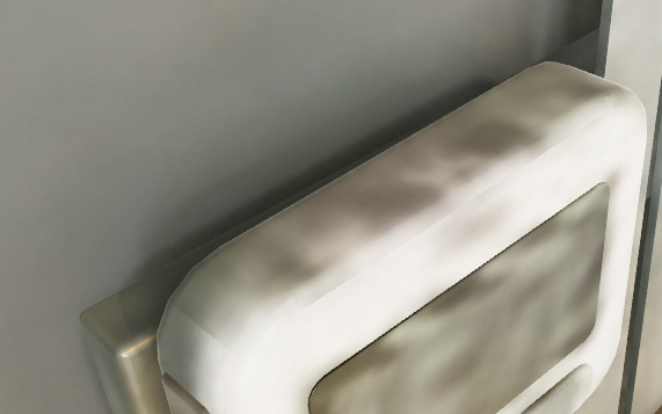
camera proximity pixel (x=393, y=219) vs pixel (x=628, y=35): pixel (x=393, y=219)
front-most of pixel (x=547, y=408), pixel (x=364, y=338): pixel (x=364, y=338)
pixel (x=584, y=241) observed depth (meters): 0.150
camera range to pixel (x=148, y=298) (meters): 0.132
